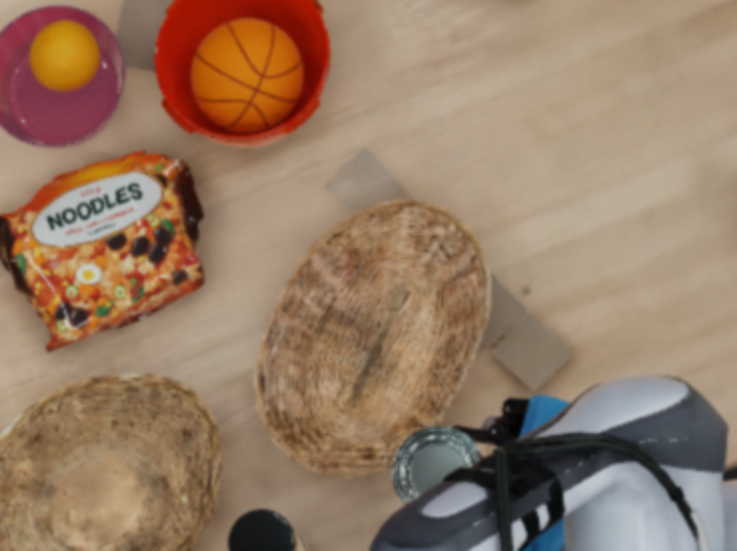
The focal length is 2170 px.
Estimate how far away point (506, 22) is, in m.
1.746
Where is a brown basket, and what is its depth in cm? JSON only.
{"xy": [454, 350], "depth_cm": 169.7}
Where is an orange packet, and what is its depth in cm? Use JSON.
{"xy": [66, 252], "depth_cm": 173.7}
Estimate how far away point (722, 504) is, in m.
1.304
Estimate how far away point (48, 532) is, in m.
1.752
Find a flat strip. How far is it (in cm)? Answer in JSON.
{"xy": [516, 350], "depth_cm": 169.9}
